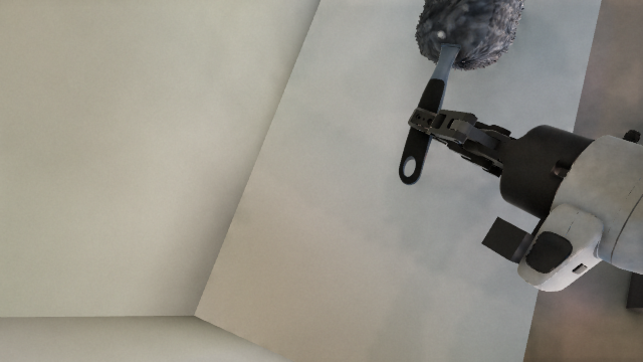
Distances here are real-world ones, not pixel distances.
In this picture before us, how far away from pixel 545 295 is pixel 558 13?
0.950 m

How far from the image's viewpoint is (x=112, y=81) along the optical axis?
0.337m

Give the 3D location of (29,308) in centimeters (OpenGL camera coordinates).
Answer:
(-23.7, -10.3, -32.0)

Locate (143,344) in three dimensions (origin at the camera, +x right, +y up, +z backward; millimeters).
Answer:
(-160, -146, -353)

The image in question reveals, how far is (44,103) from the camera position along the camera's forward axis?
291 mm

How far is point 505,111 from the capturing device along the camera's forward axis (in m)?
0.513

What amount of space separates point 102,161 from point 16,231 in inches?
3.33

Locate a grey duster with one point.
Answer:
[474, 46]

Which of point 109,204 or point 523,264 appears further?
point 109,204

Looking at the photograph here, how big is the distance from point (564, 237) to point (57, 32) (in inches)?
15.69

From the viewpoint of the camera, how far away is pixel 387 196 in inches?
20.47

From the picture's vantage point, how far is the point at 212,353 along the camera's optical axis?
0.400 meters

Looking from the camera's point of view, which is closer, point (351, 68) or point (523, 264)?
point (523, 264)

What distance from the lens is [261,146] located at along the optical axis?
59.5cm

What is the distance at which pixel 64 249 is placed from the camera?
0.336 metres

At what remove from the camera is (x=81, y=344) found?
30.4 cm

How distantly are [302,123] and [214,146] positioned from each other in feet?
0.497

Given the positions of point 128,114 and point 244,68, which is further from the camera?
point 244,68
